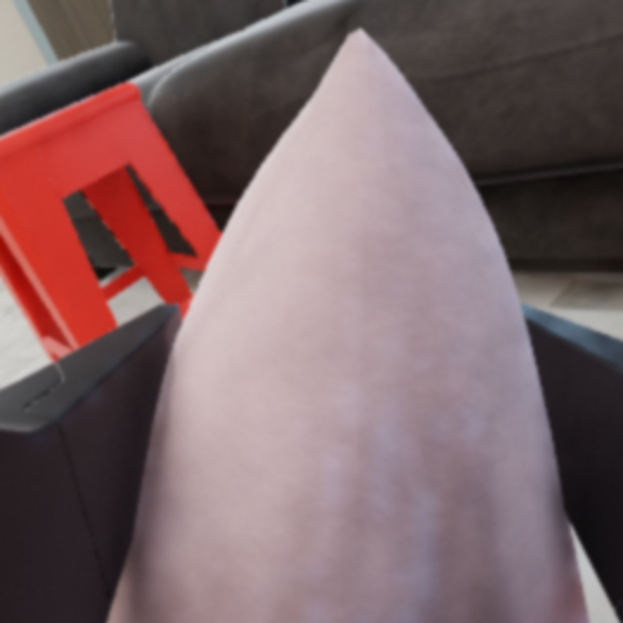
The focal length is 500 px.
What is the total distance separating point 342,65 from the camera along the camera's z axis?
0.064 metres

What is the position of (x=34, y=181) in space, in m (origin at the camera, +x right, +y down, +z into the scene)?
(-0.353, -0.156, 0.599)

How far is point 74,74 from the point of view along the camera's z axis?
4.501 ft

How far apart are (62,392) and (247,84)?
75.8 centimetres

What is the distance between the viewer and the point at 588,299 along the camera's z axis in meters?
0.732

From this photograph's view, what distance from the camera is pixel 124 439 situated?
2.98 inches

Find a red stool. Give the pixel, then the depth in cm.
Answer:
[98,138], 65.2 cm

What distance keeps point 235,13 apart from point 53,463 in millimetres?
1464

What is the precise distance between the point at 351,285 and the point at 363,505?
0.081 ft

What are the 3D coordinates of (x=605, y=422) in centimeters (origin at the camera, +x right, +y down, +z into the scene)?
(4.3, 1.8, 8.0)

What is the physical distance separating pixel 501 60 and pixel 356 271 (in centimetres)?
57.5

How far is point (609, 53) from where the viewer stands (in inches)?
19.52

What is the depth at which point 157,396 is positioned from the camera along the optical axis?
0.089 m

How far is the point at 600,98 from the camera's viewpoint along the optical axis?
51.8 cm

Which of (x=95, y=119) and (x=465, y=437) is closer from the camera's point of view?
(x=465, y=437)

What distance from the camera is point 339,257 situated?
0.056 m
